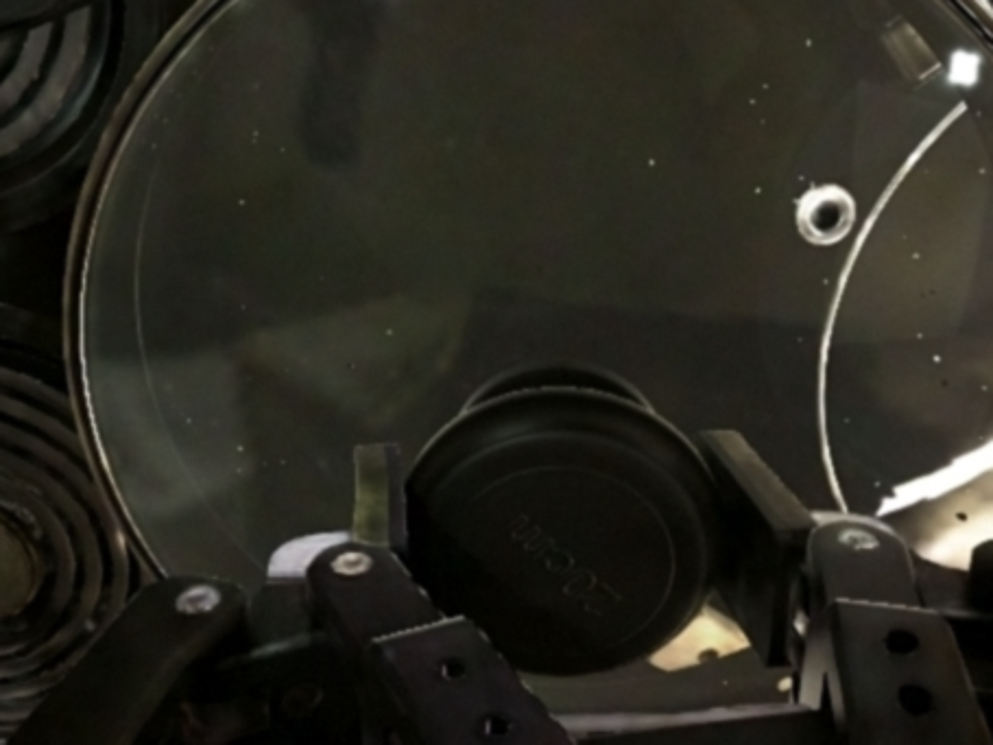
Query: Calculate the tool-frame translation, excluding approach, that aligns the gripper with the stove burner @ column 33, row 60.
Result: left: 14.5 centimetres, then up: 6.7 centimetres
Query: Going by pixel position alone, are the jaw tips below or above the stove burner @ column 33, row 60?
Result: below
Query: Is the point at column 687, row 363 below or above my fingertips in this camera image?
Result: above
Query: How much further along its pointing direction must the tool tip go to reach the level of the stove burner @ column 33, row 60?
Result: 21.5 centimetres
